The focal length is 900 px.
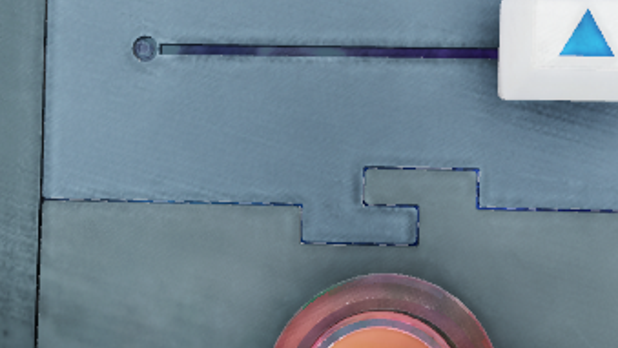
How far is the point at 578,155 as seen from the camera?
0.12 meters

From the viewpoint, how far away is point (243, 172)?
0.13 metres

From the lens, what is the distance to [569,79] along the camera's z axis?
113mm

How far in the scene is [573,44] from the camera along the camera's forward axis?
110 millimetres

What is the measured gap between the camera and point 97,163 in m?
0.13

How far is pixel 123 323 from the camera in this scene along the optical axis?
0.427ft

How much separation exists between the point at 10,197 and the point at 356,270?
51mm

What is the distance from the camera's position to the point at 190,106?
0.13m

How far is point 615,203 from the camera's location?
0.12 m

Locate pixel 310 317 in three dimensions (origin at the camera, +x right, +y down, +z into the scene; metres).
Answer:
(0.000, 0.020, 0.123)

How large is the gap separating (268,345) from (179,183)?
0.03 metres

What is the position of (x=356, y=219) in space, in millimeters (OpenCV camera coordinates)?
(7, 7, 127)

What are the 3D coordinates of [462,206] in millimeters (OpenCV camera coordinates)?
(22, 5, 126)

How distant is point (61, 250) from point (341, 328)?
0.141ft

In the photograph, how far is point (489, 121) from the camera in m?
0.13

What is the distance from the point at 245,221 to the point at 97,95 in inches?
1.10

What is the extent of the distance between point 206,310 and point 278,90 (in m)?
0.03
